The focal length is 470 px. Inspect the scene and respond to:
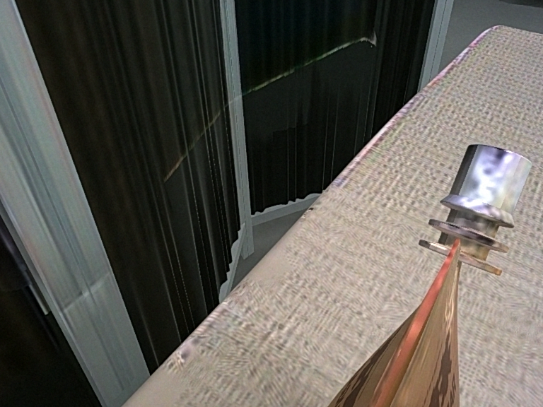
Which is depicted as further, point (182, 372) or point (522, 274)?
point (522, 274)

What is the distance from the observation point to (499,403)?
0.25 metres

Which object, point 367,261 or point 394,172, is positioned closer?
point 367,261

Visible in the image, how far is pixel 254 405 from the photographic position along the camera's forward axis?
250 mm

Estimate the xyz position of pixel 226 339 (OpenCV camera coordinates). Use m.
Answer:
(-0.027, 0.081, 0.282)

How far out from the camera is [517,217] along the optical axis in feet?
1.17

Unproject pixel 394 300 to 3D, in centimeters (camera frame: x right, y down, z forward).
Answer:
(7.9, 6.2, 30.0)

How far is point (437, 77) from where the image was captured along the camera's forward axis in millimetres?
541

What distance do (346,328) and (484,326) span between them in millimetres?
84

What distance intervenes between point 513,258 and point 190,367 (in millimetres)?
229

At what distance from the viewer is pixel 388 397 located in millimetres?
64

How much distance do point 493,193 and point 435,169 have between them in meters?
0.32

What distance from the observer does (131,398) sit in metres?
0.26

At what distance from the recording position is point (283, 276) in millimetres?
318

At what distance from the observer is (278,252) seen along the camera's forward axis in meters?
0.34

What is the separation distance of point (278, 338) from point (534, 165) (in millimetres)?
282
